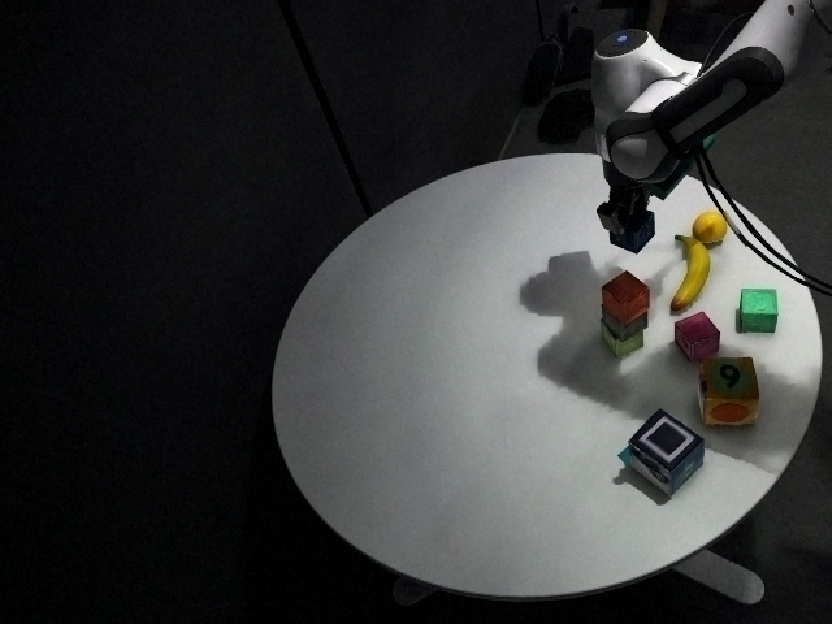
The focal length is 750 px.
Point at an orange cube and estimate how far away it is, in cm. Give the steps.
Location: (625, 286)
Edge pixels: (607, 310), (644, 284)
Apparent size = √((644 - 607)² + (310 - 284)²) = 45 px
Physical size ≈ 7.7 cm
Distance = focal length × physical size / apparent size = 750 × 7.7 / 45 = 128.3 cm
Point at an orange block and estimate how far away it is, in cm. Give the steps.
Location: (733, 395)
Edge pixels: (728, 357), (728, 423)
Apparent size = 423 - 357 = 66 px
Physical size ≈ 10.2 cm
Distance = focal length × physical size / apparent size = 750 × 10.2 / 66 = 115.9 cm
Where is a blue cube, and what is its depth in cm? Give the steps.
Location: (641, 238)
Edge pixels: (618, 246), (653, 212)
Apparent size = √((653 - 618)² + (246 - 212)²) = 49 px
Physical size ≈ 8.0 cm
Distance = focal length × physical size / apparent size = 750 × 8.0 / 49 = 122.4 cm
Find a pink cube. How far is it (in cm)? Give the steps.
Location: (701, 333)
Edge pixels: (677, 344), (717, 328)
Apparent size = √((717 - 677)² + (344 - 328)²) = 43 px
Physical size ≈ 7.6 cm
Distance = focal length × physical size / apparent size = 750 × 7.6 / 43 = 132.6 cm
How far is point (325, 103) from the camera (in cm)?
182.2
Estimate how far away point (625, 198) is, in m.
1.171
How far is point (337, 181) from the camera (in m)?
1.872
